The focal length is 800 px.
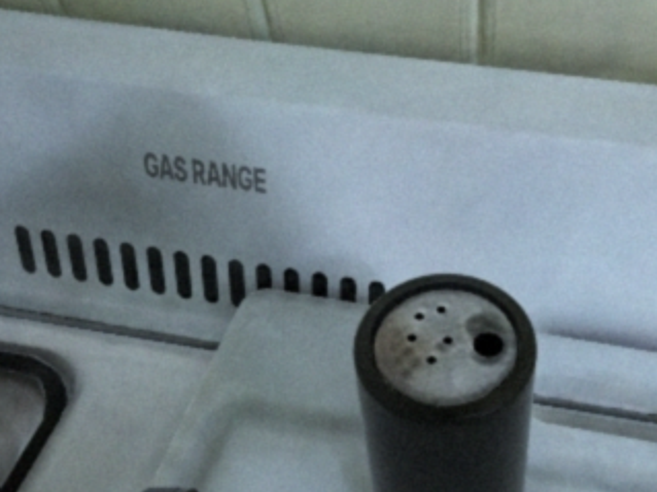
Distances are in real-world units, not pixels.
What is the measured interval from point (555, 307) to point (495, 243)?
32mm

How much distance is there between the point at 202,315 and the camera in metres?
0.326

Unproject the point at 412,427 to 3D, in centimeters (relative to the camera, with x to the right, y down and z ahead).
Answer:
(1.6, 3.5, 15.3)

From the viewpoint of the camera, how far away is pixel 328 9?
305 millimetres

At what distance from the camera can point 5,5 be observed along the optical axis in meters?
0.349

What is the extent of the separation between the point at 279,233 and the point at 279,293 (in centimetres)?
2.2

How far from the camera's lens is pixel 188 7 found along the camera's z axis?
12.72 inches

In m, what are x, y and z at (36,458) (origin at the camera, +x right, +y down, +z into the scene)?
(-0.105, 0.079, 0.316)

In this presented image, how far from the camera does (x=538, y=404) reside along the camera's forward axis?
30.1 cm

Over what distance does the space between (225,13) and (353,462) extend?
6.95 inches

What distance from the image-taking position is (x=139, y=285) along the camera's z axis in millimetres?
328

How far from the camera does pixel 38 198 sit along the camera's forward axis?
32.6cm

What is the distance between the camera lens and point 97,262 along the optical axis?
1.082 feet

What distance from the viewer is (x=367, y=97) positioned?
0.892ft

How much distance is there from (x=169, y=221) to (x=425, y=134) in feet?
0.342

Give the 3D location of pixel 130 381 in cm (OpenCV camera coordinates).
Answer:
(-7.6, 5.4, 33.4)

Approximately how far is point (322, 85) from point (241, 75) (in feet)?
0.094

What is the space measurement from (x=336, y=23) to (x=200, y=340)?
13.9 cm
